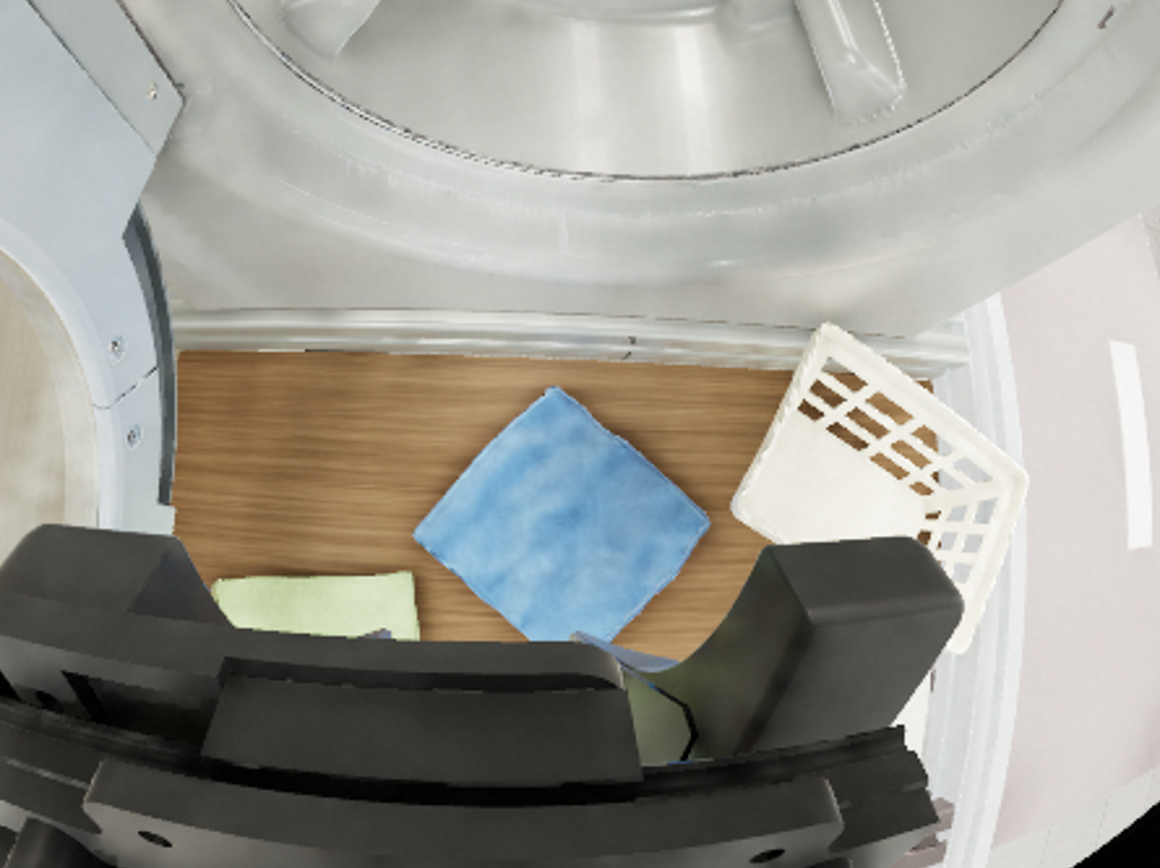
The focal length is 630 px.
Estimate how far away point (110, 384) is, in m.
0.154
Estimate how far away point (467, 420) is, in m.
0.309
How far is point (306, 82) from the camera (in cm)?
17.0
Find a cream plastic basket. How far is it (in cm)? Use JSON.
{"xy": [830, 475], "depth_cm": 30.1}
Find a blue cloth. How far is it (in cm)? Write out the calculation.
Pixel: (535, 504)
Opposite edges: (479, 454), (646, 601)
Apparent size = sqrt((646 - 479)**2 + (601 - 454)**2) = 222 px
True size ~ 10.6 cm
Depth = focal length * true size / apparent size = 630 * 10.6 / 222 = 30.1 cm
